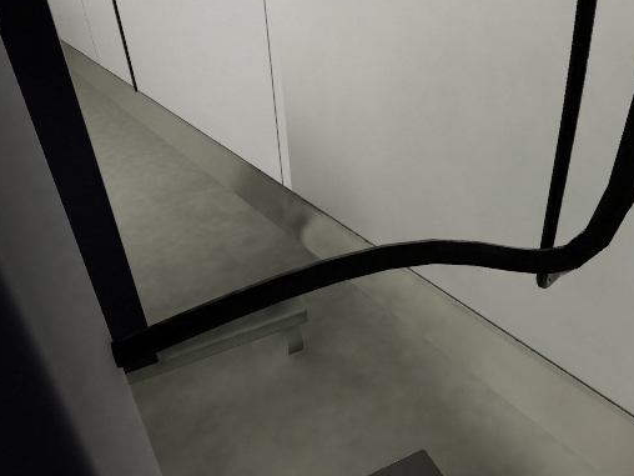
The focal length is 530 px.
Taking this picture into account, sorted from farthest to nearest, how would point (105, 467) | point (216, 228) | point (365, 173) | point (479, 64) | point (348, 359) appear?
point (216, 228)
point (365, 173)
point (348, 359)
point (479, 64)
point (105, 467)

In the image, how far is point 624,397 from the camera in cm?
74.2

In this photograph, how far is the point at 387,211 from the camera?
1040 mm

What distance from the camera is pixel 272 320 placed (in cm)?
89.2

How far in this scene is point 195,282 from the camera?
1166 mm

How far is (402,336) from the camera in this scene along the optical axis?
99.5 centimetres

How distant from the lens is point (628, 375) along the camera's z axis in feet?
2.373

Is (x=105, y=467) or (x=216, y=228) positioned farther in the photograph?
(x=216, y=228)

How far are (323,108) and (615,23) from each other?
1.985ft

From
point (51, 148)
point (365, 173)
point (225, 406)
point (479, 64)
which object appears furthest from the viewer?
point (365, 173)

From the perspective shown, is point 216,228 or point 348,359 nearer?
point 348,359

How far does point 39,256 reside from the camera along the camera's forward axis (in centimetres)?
6.2

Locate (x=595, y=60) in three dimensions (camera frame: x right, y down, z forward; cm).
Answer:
(32.2, -20.5, 60.3)

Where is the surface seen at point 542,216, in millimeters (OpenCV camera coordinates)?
(320, -30, 744)

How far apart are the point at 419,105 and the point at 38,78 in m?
0.549

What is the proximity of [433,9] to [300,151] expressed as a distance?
0.527 metres

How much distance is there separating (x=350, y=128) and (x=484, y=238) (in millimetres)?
353

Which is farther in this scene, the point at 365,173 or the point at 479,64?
the point at 365,173

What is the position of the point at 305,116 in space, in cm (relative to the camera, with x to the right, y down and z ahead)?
(-2.5, -26.4, 115.8)

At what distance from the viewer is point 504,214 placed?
0.798m

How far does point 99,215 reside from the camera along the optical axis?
0.669 metres

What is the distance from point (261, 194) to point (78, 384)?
4.473 feet

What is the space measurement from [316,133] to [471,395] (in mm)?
614
